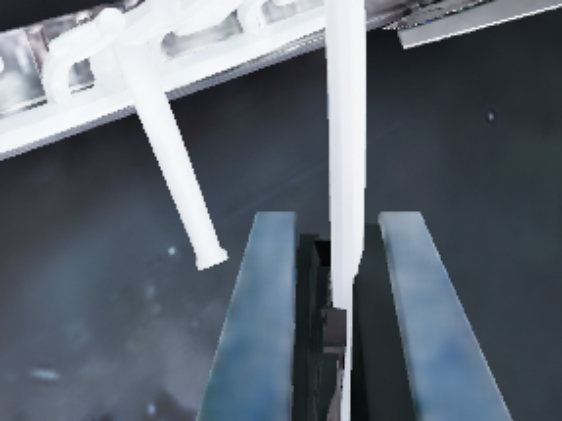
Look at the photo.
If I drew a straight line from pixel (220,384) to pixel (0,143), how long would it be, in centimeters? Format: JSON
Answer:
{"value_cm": 10.4}
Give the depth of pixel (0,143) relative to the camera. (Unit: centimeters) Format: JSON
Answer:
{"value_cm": 15.9}
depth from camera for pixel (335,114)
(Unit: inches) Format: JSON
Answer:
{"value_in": 3.0}
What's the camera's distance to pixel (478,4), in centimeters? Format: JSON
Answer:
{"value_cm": 20.0}
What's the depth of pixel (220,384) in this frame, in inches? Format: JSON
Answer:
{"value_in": 2.6}
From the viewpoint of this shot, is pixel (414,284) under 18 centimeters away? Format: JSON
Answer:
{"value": true}
